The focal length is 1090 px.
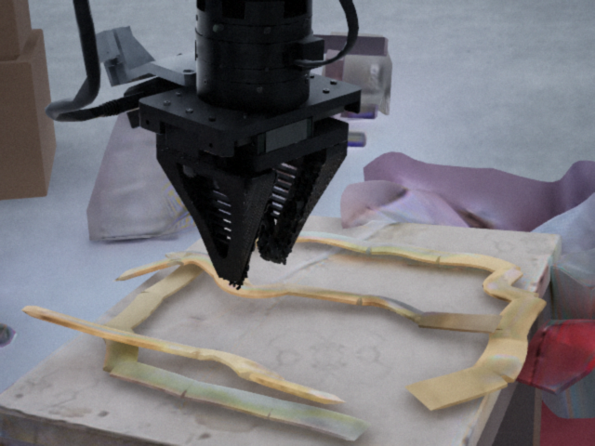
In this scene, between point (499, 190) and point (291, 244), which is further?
point (499, 190)

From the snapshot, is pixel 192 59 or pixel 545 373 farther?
pixel 545 373

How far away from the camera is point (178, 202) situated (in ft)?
6.729

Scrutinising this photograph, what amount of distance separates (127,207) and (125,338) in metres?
1.404

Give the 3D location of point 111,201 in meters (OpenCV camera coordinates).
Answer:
(-0.344, -0.040, 2.017)

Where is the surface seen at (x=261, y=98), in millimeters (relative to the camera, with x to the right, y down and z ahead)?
(-17, -60, 527)

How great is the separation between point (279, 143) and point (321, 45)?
0.052 m

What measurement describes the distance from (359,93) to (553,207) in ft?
1.985

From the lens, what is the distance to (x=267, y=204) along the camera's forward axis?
544 millimetres

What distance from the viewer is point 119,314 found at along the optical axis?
0.693 meters

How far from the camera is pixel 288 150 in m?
0.536

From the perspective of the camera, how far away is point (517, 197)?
1.123 metres

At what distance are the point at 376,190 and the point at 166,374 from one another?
333 millimetres

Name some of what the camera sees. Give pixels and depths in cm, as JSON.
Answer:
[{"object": "bent yellow-orange strip", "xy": [266, 373], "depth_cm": 61.0}]

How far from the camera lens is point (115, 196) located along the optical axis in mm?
2007

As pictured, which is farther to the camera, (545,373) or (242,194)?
(545,373)

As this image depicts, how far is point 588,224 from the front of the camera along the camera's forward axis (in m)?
0.897

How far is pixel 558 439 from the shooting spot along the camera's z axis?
939mm
